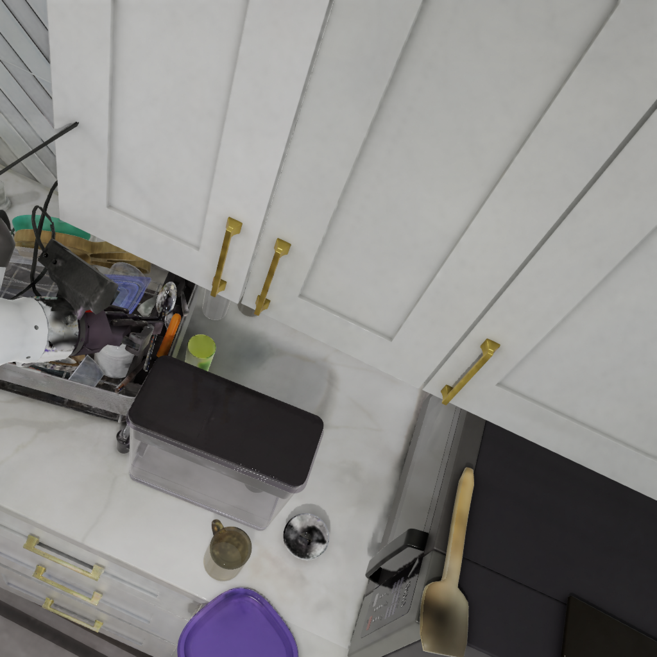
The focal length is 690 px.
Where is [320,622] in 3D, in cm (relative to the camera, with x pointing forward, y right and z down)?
(118.5, -1.4, 50.4)

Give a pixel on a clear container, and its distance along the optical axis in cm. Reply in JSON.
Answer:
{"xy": [197, 483], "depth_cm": 114.1}

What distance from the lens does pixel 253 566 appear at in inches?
47.38

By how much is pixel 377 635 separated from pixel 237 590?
0.266 m

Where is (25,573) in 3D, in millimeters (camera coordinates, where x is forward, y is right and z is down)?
(1552, -681, 551)

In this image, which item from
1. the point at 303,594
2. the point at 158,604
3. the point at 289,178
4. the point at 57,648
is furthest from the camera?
the point at 57,648

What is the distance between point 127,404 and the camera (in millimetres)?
1185

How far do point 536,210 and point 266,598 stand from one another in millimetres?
808

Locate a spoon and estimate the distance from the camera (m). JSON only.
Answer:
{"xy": [167, 300], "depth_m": 1.085}

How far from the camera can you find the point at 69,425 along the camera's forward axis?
124.7cm

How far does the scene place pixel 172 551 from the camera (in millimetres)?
1180

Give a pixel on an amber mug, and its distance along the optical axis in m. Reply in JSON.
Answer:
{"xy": [224, 550], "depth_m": 1.119}

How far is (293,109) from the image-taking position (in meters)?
0.740

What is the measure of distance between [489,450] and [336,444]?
1.258 feet

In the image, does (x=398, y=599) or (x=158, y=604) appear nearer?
(x=398, y=599)

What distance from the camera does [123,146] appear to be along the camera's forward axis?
0.879 meters

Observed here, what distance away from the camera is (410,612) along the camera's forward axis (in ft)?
3.067

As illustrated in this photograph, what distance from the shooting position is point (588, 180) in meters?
0.687

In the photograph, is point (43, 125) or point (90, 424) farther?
point (43, 125)

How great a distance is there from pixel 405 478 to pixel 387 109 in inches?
30.75

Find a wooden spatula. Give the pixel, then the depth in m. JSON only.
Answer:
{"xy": [444, 627], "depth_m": 0.893}
